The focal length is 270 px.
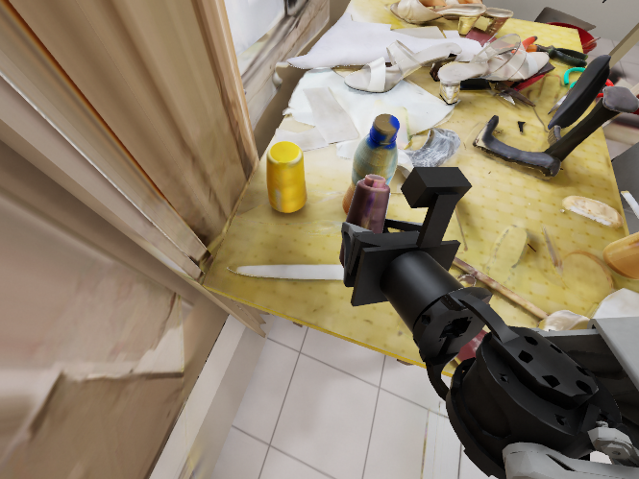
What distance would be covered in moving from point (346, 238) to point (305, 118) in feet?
1.273

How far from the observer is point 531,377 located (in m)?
0.144

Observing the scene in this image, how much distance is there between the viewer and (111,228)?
27.5 centimetres

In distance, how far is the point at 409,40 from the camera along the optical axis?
70.1cm

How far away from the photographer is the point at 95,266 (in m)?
0.271

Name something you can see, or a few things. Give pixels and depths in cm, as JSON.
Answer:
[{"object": "white strip", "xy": [307, 275], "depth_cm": 42.6}, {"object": "white sandal", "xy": [377, 74], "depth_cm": 61.3}, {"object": "maroon thread cone", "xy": [364, 200], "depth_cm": 30.0}]

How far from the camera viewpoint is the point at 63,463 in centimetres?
32.0

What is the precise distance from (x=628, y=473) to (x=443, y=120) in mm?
630

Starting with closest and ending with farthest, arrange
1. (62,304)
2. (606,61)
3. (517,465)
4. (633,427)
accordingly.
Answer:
(517,465) → (633,427) → (62,304) → (606,61)

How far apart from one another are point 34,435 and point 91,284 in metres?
0.161

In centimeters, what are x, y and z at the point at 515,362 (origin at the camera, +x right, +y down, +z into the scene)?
(10.5, 6.6, 15.1)

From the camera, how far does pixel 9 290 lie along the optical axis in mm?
203

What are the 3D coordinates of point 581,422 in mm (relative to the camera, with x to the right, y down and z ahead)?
(121, 84, 132)

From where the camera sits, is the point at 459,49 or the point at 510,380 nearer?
the point at 510,380

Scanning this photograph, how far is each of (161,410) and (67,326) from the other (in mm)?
361

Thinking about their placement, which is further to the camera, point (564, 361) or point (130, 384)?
point (130, 384)

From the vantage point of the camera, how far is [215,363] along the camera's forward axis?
2.406ft

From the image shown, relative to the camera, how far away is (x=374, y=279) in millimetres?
253
